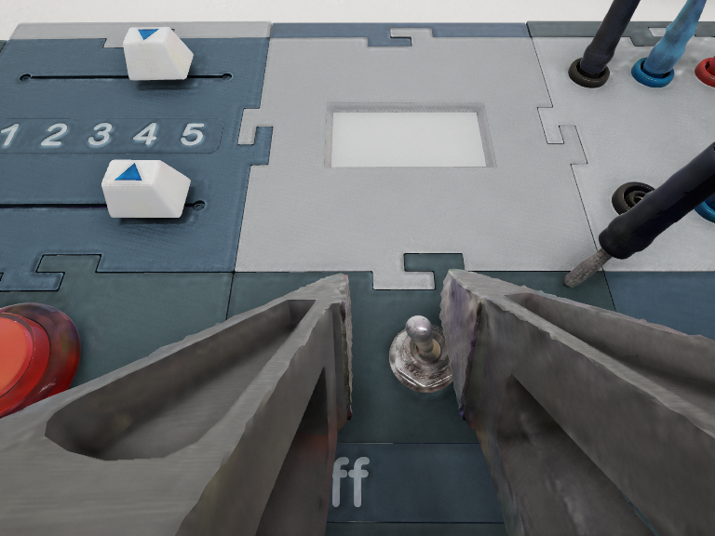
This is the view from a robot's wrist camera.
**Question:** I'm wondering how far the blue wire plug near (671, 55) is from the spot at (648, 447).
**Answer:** 0.157 m.

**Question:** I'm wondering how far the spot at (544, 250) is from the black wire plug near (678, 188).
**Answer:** 0.037 m.

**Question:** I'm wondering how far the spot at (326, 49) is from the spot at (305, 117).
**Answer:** 0.036 m.

